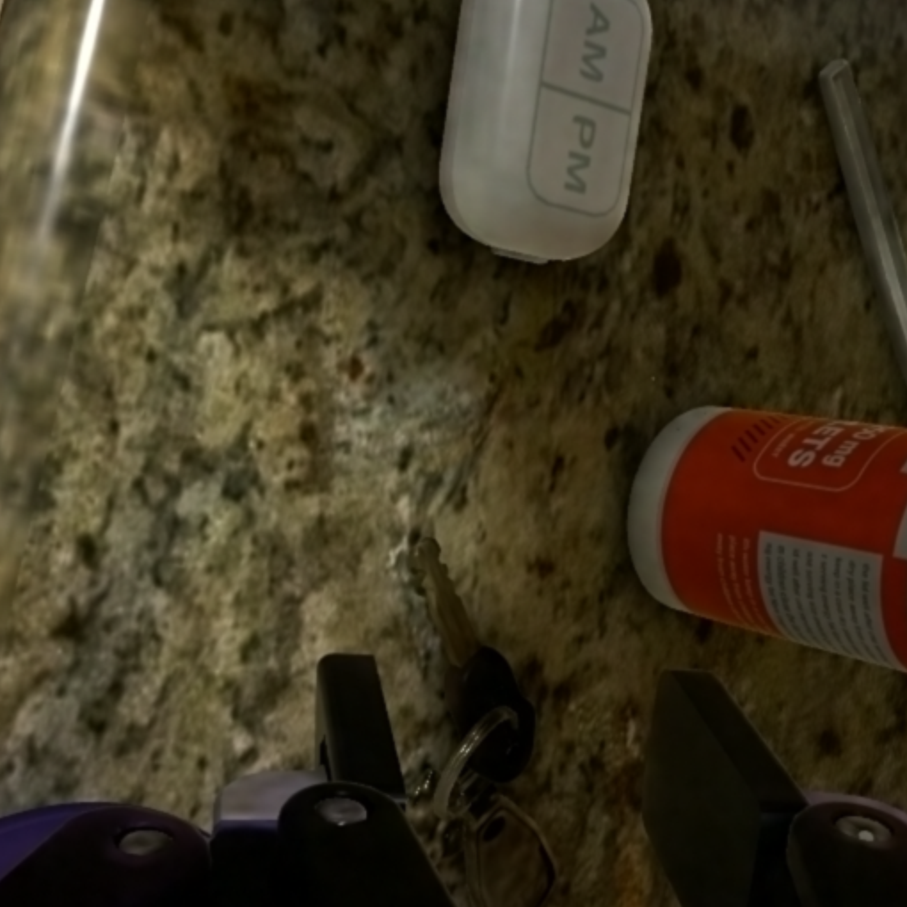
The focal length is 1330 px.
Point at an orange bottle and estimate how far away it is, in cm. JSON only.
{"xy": [849, 539], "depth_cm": 26.5}
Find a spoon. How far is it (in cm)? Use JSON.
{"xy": [870, 224], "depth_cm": 34.6}
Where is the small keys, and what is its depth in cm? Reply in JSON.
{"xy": [493, 703], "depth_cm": 28.4}
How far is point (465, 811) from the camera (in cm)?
28.9
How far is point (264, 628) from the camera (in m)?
0.256
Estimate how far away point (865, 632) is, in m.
0.267
